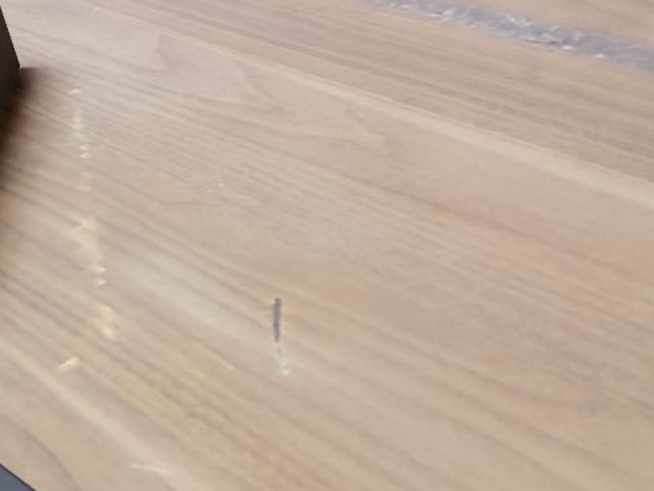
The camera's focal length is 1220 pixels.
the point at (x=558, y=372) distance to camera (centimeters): 33
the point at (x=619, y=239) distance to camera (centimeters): 38
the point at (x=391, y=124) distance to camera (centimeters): 46
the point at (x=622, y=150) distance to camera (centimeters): 42
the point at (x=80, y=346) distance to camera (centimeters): 37
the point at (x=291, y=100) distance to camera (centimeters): 49
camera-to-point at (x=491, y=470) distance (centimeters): 30
